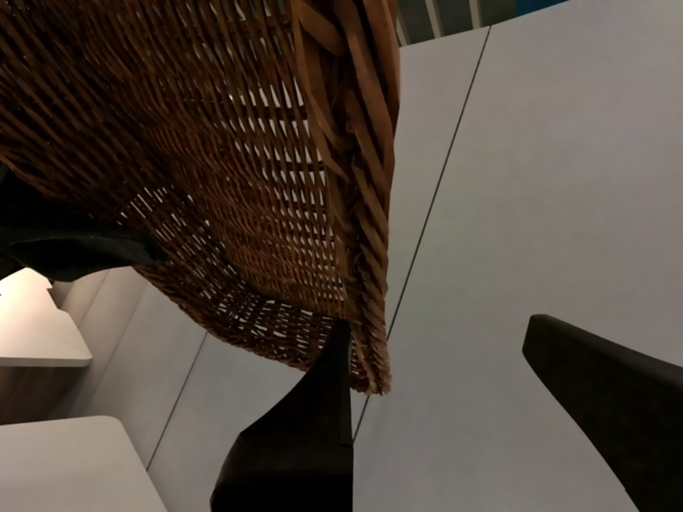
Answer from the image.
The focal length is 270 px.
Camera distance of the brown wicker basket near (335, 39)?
3.9 centimeters.
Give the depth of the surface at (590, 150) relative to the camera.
33.7 centimeters.
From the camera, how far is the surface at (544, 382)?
11.0 centimeters.
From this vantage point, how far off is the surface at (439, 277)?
38.2 centimeters.
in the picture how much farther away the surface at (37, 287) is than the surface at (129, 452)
76.5 centimeters.
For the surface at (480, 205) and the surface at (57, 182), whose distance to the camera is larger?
The surface at (480, 205).
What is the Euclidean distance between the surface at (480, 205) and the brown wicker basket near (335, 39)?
40.5 centimeters.
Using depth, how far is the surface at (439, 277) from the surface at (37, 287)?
192.5 centimeters.
